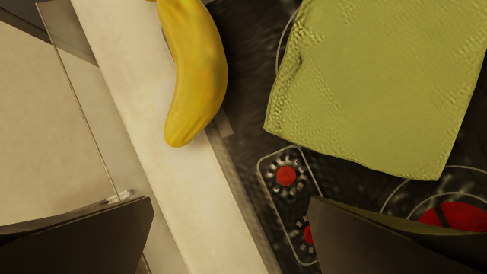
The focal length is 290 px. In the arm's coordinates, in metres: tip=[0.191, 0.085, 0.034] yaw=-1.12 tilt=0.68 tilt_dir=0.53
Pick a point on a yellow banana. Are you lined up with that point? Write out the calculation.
Yellow banana: pixel (202, 80)
Going straight down, the gripper lands at: (240, 186)
Offset right in the image ≈ -0.018 m
Offset up in the image ≈ 0.059 m
Image right, in the arm's axes = (cos(yaw), sin(yaw)) = (cos(-1.12), sin(-1.12)) = (0.436, -0.900)
Image up, in the arm's axes = (-sin(yaw), cos(yaw)) = (0.900, 0.436)
Move = offset right * image right + offset up * image up = -0.018 * (0.436, -0.900) + 0.059 * (0.900, 0.436) = (0.045, 0.042) m
Goal = tip + move = (0.191, 0.085) + (0.045, 0.042) = (0.236, 0.127) m
Length of the move = sqrt(0.045^2 + 0.042^2) = 0.062 m
Lined up (within 0.02 m)? 0.062 >= 0.02, so no
